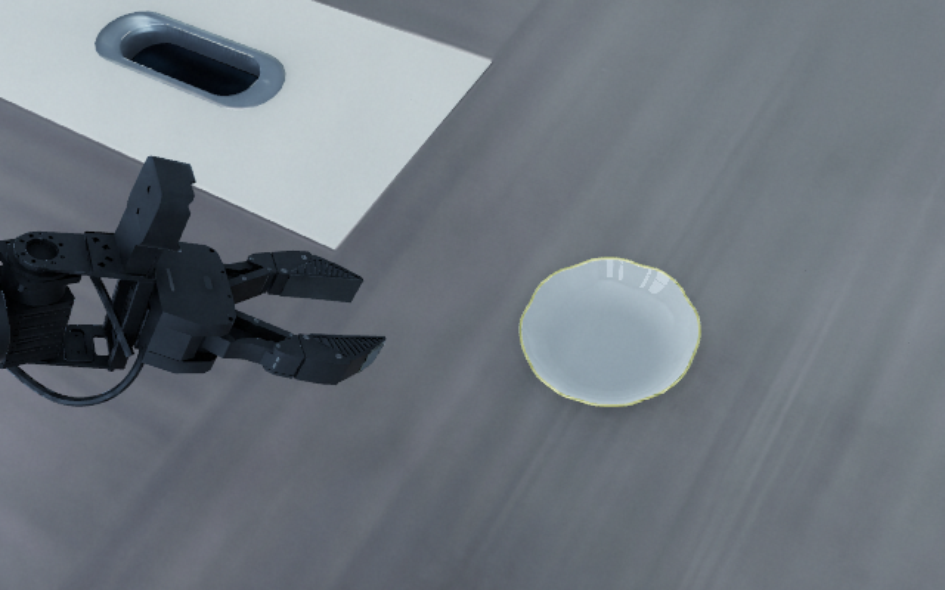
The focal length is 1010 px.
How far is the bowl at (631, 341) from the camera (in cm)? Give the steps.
Physical span ≈ 15.4 cm
Edge pixels: (525, 307), (693, 357)
Span in pixels = √((693 − 525)² + (357 − 307)²) = 175 px
Distance from the camera = focal length × physical span / span in pixels = 1010 × 15.4 / 175 = 88.9 cm
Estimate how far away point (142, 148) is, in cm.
112.5
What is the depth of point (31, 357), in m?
0.709
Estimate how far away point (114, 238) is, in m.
0.698
